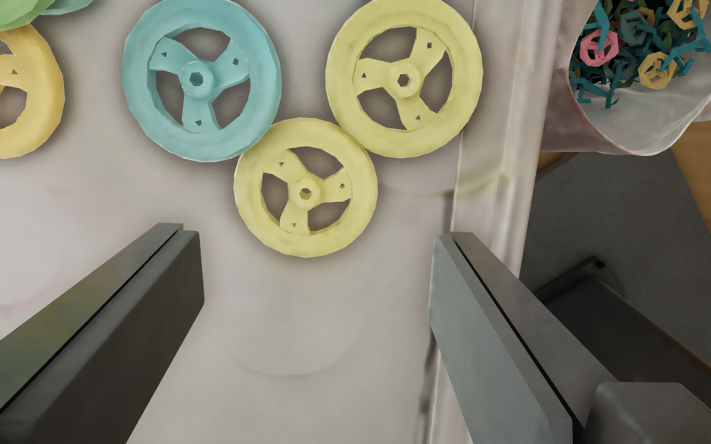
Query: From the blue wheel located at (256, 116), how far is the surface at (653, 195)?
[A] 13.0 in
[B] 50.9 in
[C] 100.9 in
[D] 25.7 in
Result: [D] 25.7 in
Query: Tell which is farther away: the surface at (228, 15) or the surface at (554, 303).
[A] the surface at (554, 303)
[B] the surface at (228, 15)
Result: [A] the surface at (554, 303)
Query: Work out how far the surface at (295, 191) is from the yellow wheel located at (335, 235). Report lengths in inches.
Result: 0.5 in
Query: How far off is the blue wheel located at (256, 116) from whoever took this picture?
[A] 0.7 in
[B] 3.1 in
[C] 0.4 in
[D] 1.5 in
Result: [B] 3.1 in
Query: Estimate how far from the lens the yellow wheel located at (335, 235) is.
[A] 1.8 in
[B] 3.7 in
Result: [B] 3.7 in
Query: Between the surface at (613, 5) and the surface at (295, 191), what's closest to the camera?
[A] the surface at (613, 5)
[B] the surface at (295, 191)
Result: [B] the surface at (295, 191)
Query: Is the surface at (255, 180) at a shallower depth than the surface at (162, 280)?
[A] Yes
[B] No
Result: [B] No
